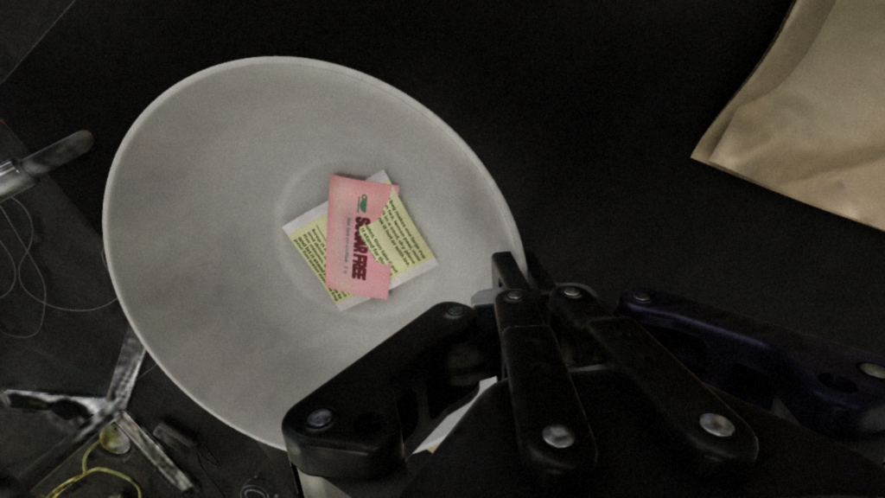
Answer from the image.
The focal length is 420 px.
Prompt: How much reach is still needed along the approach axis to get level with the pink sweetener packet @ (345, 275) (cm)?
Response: 4.8 cm from the fingertips.

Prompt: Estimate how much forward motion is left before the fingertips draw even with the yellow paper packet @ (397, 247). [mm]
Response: 45 mm.

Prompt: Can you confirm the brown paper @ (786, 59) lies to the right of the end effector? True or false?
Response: true

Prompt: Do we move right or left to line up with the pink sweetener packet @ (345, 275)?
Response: Confirmed: left.

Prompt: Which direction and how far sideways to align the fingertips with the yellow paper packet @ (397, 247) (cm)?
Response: Approximately 4.9 cm left.

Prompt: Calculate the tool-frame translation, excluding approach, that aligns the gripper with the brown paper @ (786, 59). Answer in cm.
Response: You'd move 12.1 cm right and 8.1 cm up.

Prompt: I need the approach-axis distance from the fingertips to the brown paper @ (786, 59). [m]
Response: The brown paper @ (786, 59) is 0.038 m ahead.

